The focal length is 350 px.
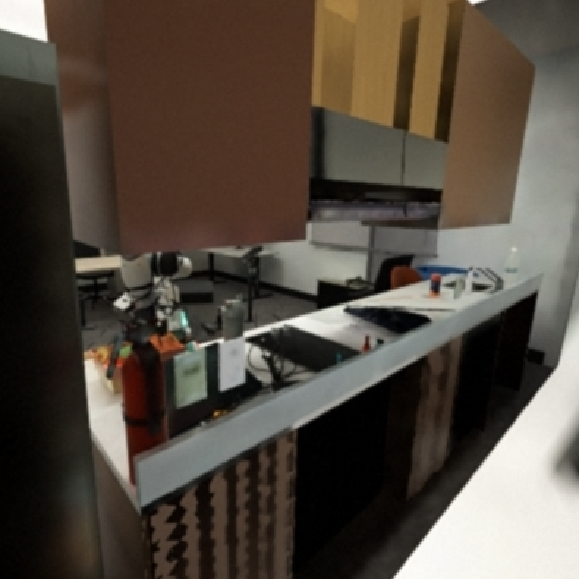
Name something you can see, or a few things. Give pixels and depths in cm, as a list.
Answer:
- red fire extinguisher [147, 428]: 68.3 cm

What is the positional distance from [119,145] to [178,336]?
1.459 meters

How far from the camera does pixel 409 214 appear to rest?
1.229 meters

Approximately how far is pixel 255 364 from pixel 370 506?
1077 mm

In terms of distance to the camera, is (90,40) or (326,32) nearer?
(90,40)

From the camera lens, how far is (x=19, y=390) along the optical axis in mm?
506

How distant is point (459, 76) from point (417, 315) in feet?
3.216

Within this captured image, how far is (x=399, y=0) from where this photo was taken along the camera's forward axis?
0.974 metres

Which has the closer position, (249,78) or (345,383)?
(249,78)

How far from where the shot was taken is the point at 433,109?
1211mm

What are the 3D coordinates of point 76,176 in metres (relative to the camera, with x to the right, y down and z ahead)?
(-0.434, -0.229, 0.677)

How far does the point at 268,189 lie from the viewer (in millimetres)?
762

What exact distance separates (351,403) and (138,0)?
1.288m

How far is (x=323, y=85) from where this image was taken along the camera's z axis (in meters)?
1.319

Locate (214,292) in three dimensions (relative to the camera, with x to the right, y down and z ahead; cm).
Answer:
(-63.2, 2.3, 286.9)

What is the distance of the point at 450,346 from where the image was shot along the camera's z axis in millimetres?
1742

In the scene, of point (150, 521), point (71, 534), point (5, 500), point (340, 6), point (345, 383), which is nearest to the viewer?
point (5, 500)

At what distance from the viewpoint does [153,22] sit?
0.530 meters
